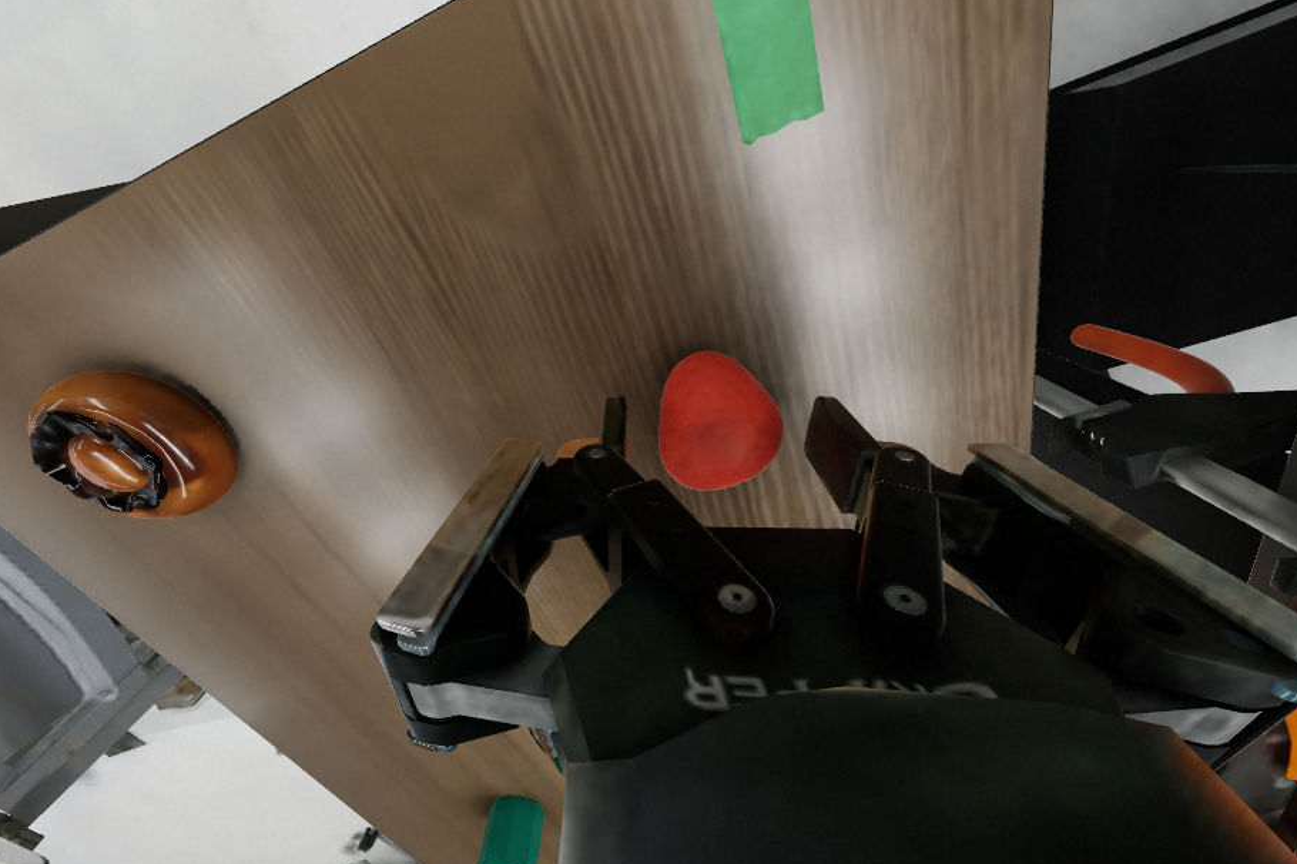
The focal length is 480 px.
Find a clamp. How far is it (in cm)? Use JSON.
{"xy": [1179, 424], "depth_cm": 23.8}
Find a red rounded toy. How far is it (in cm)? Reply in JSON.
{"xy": [713, 442], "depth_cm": 14.6}
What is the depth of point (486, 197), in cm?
15.2
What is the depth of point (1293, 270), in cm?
60.0
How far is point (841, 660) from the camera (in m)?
0.072
